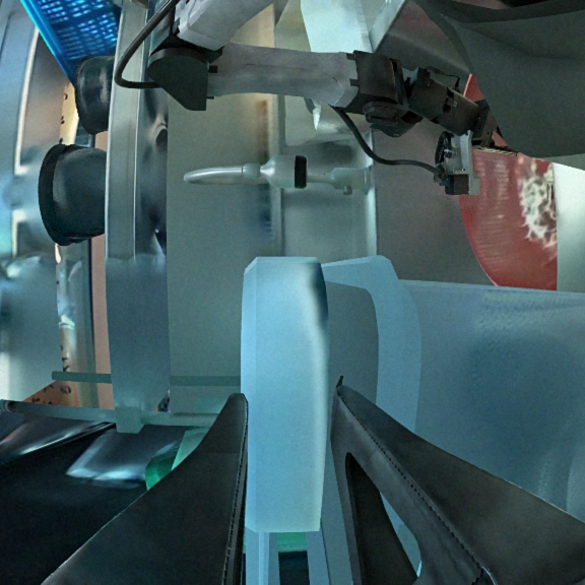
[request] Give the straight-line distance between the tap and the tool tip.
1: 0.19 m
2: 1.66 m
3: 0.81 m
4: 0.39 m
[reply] 4
